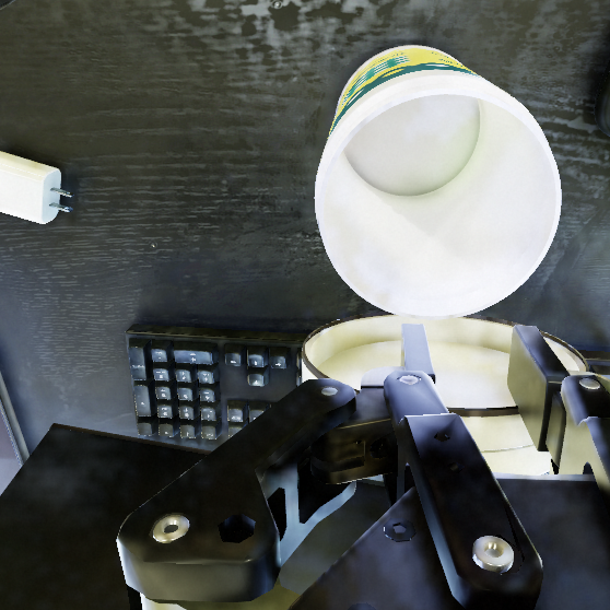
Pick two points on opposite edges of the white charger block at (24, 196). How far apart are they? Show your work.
Real size ≈ 4.3 cm
Edges: (19, 217), (35, 162)
Size in the image = √((35 − 19)² + (217 − 162)²) = 57 px
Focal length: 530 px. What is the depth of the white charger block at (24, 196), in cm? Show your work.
Distance = focal length × real size ÷ size in the image = 530 × 4.3 ÷ 57 = 40.0 cm
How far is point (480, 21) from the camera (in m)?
0.361
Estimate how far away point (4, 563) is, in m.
0.331
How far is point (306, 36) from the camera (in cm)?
36.6
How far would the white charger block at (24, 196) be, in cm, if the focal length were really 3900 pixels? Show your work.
Distance = focal length × real size ÷ size in the image = 3900 × 4.3 ÷ 57 = 294.2 cm
